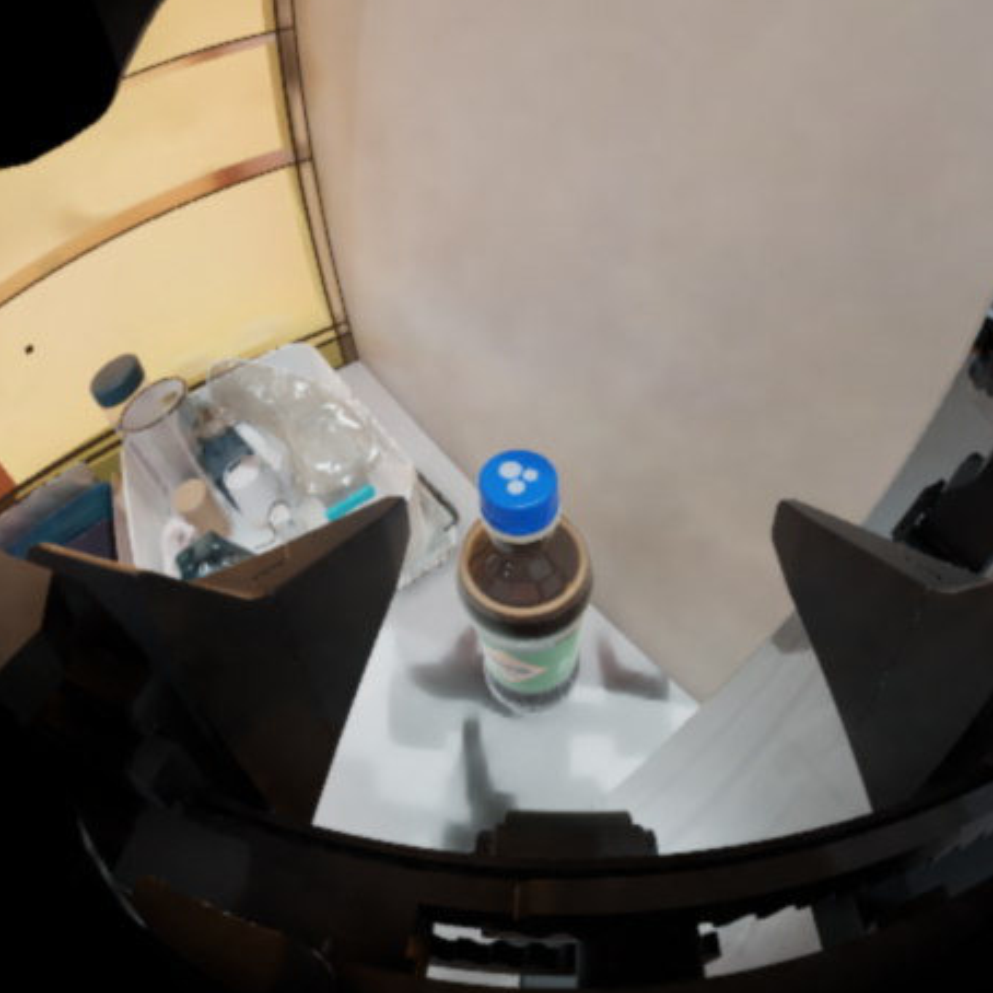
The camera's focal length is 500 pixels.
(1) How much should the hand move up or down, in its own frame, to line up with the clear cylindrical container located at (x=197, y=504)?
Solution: Down by 12.8cm.
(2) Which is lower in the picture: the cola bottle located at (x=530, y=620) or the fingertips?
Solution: The cola bottle located at (x=530, y=620).
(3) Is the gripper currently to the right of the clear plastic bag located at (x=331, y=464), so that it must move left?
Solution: Yes.
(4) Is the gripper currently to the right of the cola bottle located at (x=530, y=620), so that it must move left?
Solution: Yes.
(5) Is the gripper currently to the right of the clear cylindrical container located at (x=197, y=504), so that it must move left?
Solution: Yes.
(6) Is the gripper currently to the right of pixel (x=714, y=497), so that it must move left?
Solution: No.
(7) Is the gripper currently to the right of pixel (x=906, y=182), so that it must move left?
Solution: No.
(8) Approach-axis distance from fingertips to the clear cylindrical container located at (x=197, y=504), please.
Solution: About 22.1cm.
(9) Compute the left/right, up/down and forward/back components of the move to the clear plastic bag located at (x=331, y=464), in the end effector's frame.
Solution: Left by 20.0cm, then down by 9.9cm, then forward by 25.4cm.
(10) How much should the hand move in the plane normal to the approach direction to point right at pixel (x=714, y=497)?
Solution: Right by 6.2cm, then down by 4.6cm.
